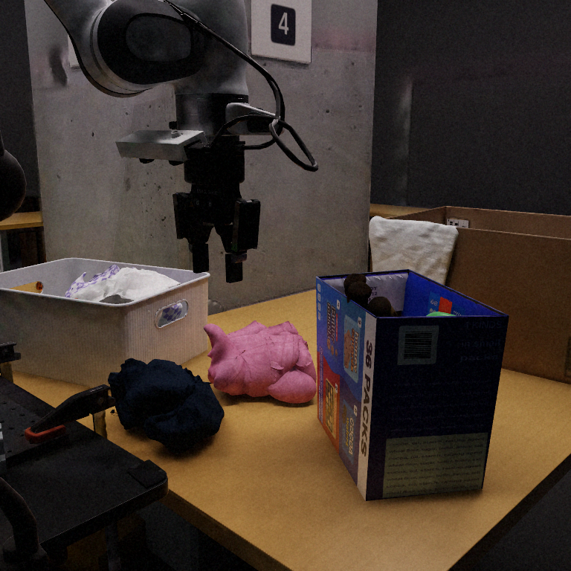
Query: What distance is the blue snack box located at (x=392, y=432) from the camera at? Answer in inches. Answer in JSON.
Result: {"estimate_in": 28.3}
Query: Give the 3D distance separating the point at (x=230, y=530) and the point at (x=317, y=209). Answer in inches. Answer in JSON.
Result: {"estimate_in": 47.7}
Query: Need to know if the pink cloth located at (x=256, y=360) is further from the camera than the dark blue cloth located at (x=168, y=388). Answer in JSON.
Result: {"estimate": true}
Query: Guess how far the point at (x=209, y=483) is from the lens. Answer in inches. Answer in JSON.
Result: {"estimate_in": 30.2}
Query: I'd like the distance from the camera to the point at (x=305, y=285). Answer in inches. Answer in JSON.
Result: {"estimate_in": 70.3}
